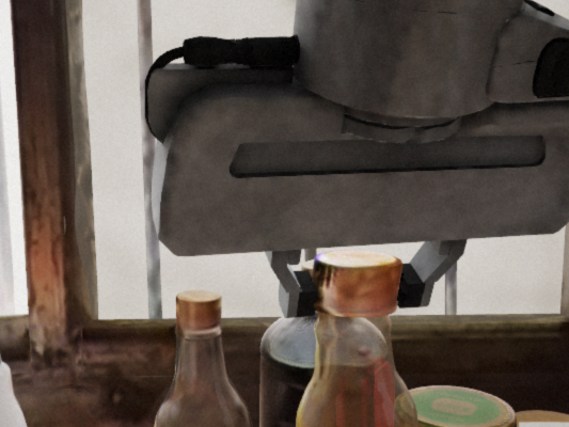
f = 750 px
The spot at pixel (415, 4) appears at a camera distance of 26 centimetres.
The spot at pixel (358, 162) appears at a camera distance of 32 centimetres.
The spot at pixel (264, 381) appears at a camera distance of 52 centimetres.
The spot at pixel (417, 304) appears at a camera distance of 38 centimetres.
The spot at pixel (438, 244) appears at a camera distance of 36 centimetres.
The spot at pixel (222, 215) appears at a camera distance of 31 centimetres.
